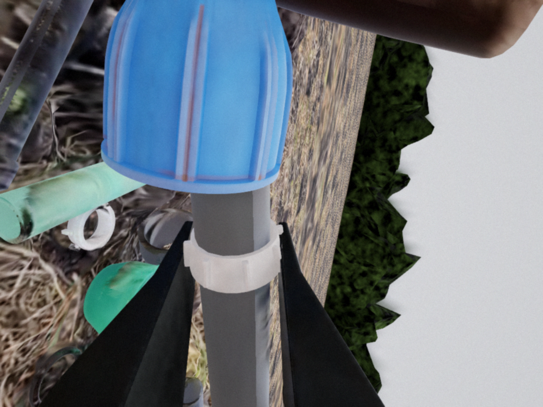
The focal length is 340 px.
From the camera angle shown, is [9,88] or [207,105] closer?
[207,105]

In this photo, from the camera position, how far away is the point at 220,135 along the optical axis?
81 millimetres

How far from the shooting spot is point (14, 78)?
0.490 ft

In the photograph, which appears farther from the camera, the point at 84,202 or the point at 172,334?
the point at 84,202

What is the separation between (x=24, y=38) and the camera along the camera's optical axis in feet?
0.503

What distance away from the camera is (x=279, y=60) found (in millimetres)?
87

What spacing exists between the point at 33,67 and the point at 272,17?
129mm

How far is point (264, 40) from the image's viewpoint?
79 mm

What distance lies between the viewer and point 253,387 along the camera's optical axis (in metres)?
0.135

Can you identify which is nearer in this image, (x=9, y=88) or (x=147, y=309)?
(x=147, y=309)

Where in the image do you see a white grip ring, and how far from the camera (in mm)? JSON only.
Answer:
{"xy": [256, 267], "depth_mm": 109}

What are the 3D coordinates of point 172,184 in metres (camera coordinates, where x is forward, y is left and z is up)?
(0.082, 0.024, 0.005)

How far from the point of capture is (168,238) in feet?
1.107

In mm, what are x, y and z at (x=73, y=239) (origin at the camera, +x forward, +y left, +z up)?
(226, 133, -24)

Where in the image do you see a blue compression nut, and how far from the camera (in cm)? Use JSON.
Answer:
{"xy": [177, 111], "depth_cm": 7.7}

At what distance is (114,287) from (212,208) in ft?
0.631

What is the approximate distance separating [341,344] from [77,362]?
67mm

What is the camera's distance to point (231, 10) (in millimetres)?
75
